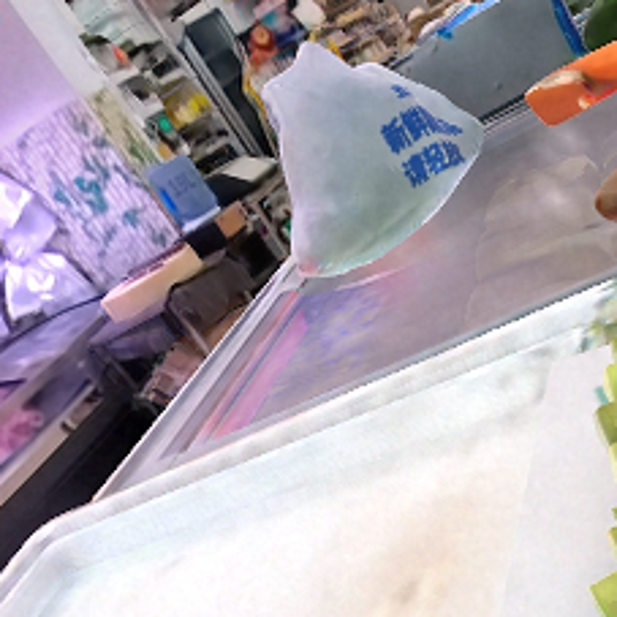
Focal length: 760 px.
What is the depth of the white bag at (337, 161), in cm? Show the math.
True size ≈ 21.7 cm
Edge pixels: (263, 107), (423, 223)
Size in pixels = √((423 − 263)² + (223 − 107)²) = 198 px
Depth = focal length × true size / size in pixels = 760 × 21.7 / 198 = 83.3 cm
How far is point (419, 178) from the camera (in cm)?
80.7
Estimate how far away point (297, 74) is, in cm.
80.3
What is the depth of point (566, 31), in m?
1.155
